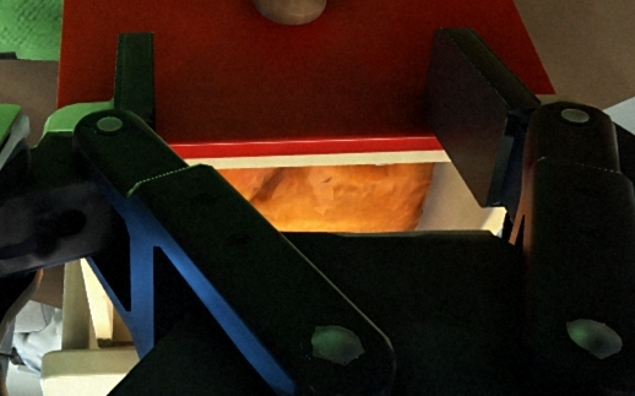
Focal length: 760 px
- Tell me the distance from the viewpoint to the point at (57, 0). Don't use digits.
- two hundred forty millimetres
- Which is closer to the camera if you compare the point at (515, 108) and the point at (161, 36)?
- the point at (515, 108)
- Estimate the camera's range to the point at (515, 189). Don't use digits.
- one hundred forty-two millimetres
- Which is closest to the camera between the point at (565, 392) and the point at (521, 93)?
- the point at (565, 392)
